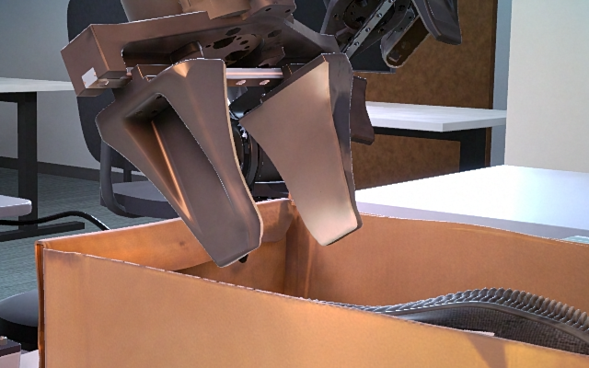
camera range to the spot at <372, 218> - 27 inches
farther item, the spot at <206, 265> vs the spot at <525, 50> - the spot at <525, 50>
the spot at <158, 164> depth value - 17 inches
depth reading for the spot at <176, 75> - 16 inches
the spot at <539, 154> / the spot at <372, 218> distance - 58 inches
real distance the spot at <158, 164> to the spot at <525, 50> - 69 inches
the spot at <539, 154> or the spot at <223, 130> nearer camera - the spot at <223, 130>
